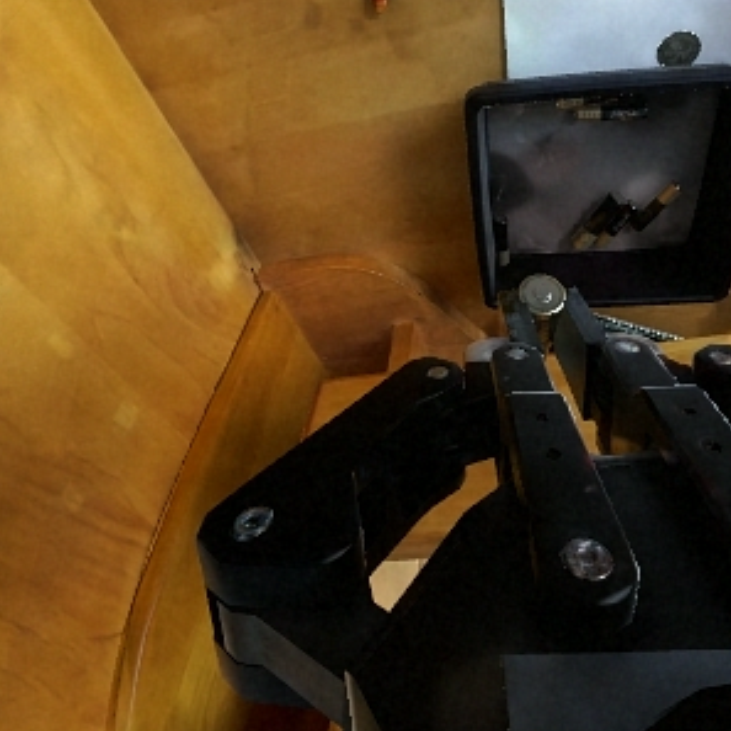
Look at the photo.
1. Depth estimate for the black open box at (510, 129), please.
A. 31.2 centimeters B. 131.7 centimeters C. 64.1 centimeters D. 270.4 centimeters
A
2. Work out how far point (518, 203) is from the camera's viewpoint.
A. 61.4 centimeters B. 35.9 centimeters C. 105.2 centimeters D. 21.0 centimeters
B
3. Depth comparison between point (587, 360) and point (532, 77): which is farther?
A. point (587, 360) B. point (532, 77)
B
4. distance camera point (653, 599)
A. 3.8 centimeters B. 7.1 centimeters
B
